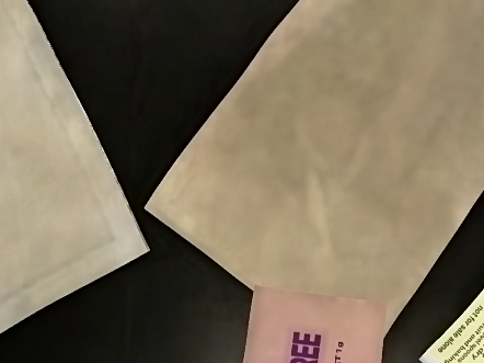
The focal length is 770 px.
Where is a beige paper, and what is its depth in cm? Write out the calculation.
Position in the image: (426, 32)
Edge pixels: (261, 47), (479, 195)
Span in pixels = √((479 − 261)² + (195 − 47)²) = 263 px
Real span ≈ 10.5 cm
Distance = focal length × real span ÷ span in pixels = 770 × 10.5 ÷ 263 = 30.7 cm
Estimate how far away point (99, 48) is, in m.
0.323
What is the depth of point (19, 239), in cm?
31.0
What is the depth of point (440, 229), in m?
0.304
